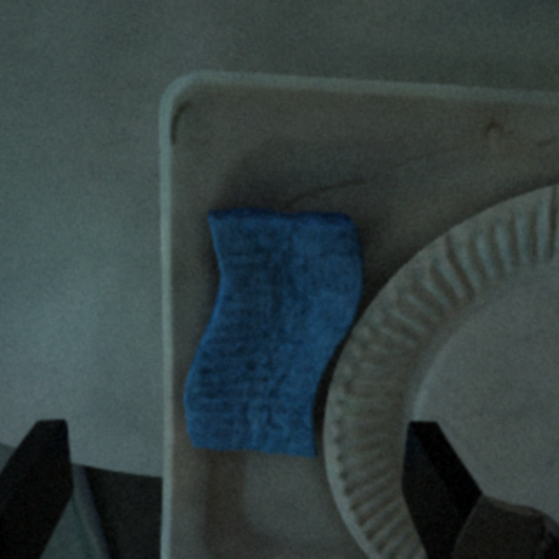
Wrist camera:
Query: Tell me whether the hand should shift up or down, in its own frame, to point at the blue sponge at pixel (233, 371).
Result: down
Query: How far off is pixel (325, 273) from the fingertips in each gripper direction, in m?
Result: right by 0.034 m, up by 0.019 m and forward by 0.081 m
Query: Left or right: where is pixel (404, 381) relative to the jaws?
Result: right
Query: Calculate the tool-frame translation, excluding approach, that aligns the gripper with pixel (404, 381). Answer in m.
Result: right by 0.074 m and down by 0.037 m
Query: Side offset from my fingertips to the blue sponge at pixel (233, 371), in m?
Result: left by 0.004 m
